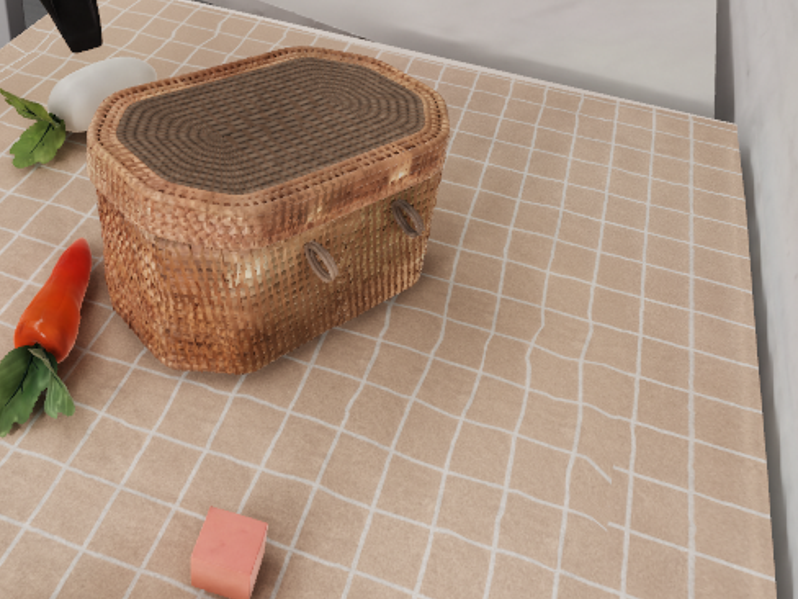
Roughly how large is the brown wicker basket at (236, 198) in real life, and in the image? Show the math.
Physical size ≈ 25.2 cm
Edges: (103, 251), (443, 166)
Size in the image = √((443 - 103)² + (251 - 166)²) = 350 px
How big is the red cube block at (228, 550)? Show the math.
Physical size ≈ 4.7 cm
Edges: (215, 593), (240, 514)
Size in the image = √((240 - 215)² + (593 - 514)²) = 83 px
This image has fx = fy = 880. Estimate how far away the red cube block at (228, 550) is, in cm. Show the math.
Depth = focal length × physical size / size in the image = 880 × 4.7 / 83 = 49.8 cm
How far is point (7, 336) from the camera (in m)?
0.65
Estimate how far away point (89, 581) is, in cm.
51.1
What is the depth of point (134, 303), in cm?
63.5
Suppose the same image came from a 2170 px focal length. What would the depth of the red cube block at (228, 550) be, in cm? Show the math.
Depth = focal length × physical size / size in the image = 2170 × 4.7 / 83 = 122.9 cm
